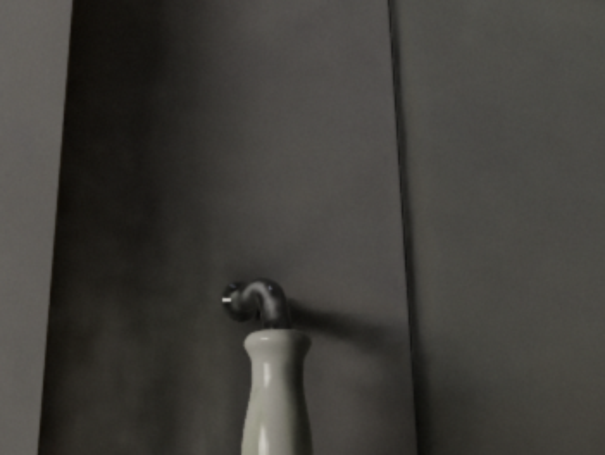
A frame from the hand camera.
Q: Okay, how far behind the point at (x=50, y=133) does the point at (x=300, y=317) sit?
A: roughly 43mm
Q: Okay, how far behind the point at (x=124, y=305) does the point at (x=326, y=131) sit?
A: roughly 57mm
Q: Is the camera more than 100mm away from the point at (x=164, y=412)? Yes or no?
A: yes
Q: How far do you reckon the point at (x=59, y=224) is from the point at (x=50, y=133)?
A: roughly 28mm
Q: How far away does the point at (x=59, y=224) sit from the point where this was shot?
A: roughly 191mm
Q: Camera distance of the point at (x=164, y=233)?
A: roughly 206mm
